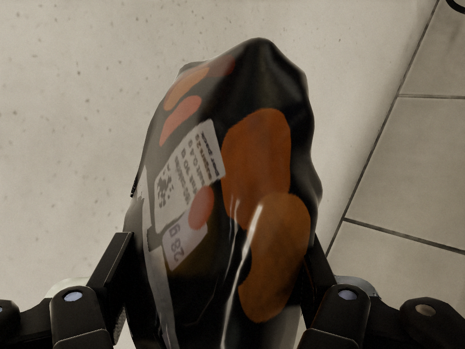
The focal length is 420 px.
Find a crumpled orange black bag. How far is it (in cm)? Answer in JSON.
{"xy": [255, 231], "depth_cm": 12.6}
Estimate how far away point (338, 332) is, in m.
0.097
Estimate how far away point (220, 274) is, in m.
0.126
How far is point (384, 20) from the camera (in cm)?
55.4
